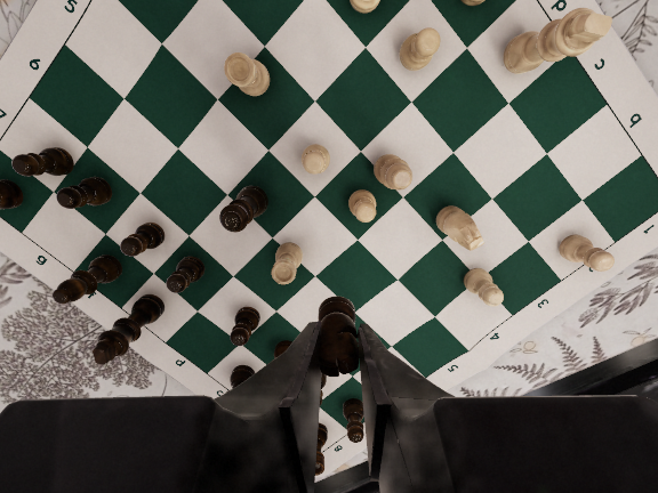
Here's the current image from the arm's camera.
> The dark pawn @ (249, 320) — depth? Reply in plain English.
The dark pawn @ (249, 320) sits about 220 mm away.
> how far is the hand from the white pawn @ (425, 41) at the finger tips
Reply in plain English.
About 128 mm.
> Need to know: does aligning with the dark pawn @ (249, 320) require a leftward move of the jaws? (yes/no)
Yes.
